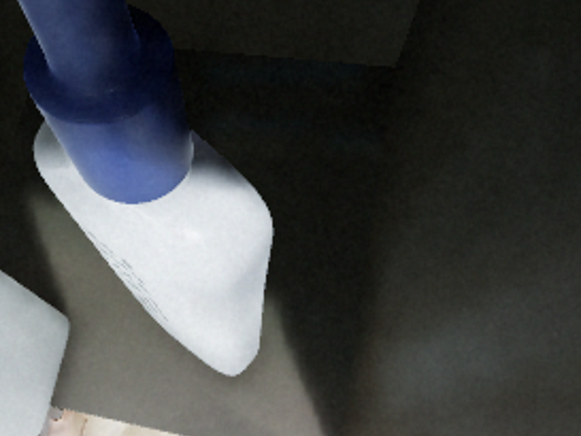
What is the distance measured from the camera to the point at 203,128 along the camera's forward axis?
242 millimetres

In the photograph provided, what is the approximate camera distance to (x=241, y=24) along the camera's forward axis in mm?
251

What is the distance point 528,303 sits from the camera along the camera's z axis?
0.230ft

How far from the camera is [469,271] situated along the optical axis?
95 millimetres

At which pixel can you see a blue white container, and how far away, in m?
(192, 266), 0.081 m

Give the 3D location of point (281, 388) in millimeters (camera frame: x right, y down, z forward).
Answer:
(-5, 72, 182)

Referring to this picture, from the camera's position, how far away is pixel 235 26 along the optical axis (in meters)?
0.252

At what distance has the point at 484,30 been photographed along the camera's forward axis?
0.128m

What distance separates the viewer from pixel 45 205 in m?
0.216

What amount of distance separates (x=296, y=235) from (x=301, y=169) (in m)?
0.034

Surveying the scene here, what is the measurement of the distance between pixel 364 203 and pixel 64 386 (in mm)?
159

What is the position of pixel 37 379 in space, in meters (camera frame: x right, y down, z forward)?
(-0.100, 0.063, 0.154)

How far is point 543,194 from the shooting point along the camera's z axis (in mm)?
76
